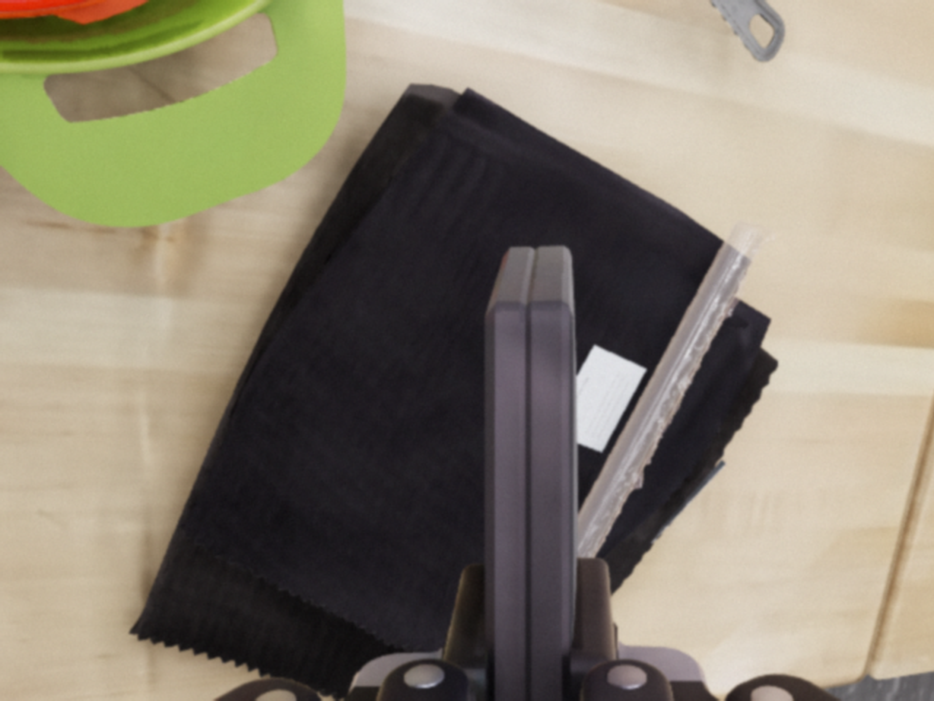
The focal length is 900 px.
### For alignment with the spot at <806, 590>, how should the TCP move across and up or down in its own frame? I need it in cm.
14.2 right and 15.0 down

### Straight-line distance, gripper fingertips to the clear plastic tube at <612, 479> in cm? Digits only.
19.8

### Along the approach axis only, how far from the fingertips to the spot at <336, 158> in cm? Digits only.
18.5

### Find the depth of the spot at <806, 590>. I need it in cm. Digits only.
50.4

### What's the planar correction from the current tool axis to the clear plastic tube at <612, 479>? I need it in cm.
2.6 right and 4.2 down

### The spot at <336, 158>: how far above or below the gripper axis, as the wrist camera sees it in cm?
8.4 up

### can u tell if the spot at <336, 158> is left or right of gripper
left

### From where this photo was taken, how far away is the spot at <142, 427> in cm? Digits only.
32.5

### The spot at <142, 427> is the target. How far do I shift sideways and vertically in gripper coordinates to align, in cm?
14.6 left and 1.1 down

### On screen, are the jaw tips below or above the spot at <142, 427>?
below

